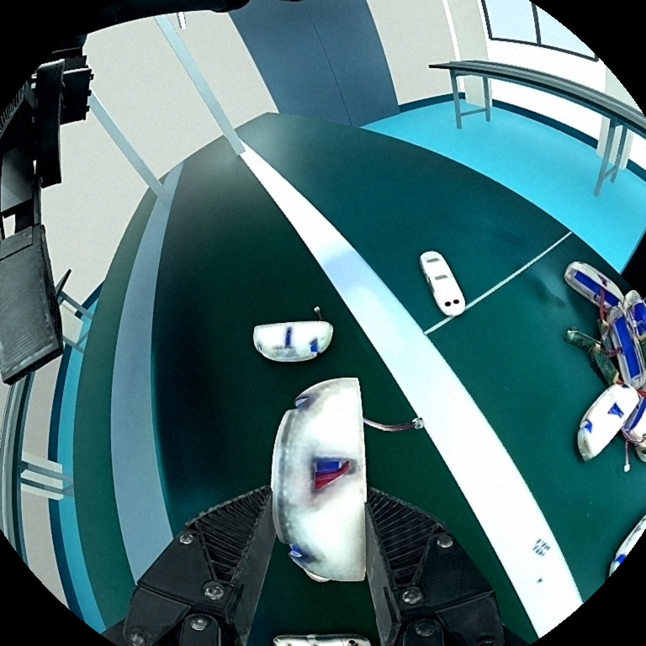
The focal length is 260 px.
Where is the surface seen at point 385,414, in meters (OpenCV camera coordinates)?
(0.059, 0.086, 0.233)

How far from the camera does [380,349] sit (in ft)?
0.89

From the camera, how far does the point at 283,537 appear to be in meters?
0.08

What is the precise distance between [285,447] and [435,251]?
297 mm

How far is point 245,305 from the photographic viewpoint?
373 mm

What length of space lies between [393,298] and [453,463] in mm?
191

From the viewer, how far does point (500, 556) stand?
0.12 meters

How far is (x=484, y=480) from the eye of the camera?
0.17 m

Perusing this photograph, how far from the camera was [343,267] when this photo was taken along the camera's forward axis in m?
0.35

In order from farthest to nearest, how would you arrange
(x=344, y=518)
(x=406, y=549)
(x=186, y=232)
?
(x=186, y=232)
(x=344, y=518)
(x=406, y=549)

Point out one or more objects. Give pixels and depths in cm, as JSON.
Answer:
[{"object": "white shell", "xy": [323, 433], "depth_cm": 10.3}, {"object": "white cover", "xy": [436, 272], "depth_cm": 29.1}, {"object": "white strip", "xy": [415, 370], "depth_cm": 24.7}]

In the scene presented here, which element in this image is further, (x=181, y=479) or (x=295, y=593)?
(x=181, y=479)

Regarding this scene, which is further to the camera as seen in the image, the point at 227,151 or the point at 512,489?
the point at 227,151

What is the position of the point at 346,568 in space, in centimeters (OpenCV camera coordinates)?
(0.9, 9.3, 6.9)

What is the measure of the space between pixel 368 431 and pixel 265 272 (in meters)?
0.28

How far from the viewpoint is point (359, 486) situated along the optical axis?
0.09 meters

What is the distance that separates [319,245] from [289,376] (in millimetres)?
209

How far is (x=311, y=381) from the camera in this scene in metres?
0.28
